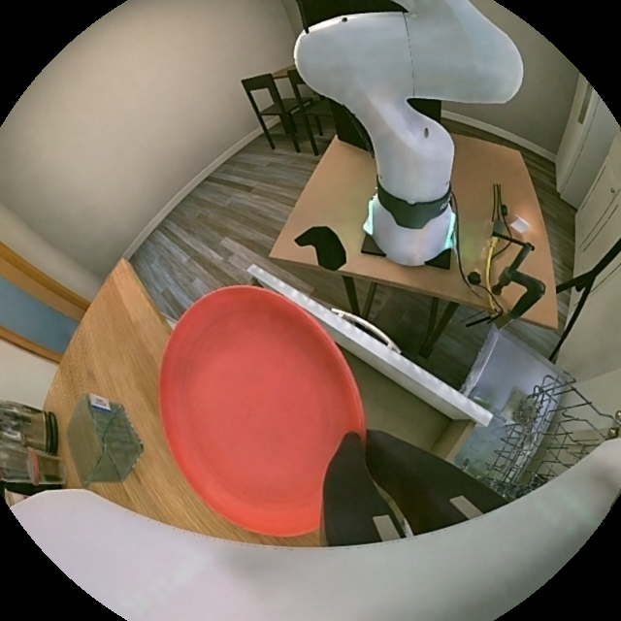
<question>Relative to the camera, is the red plate at (255,462) nearer than the clear plastic container at (117,443)?</question>
<answer>Yes.</answer>
<question>Would you say point (413,323) sits under 19in away from the camera?</question>
<answer>No.</answer>
<question>At what distance from the camera does point (215,431) appear, in inches? A rough figure will do.</question>
<answer>8in.</answer>
<question>depth of point (591,327)
(Unit: inches) A rough figure will do.</question>
<answer>23in.</answer>
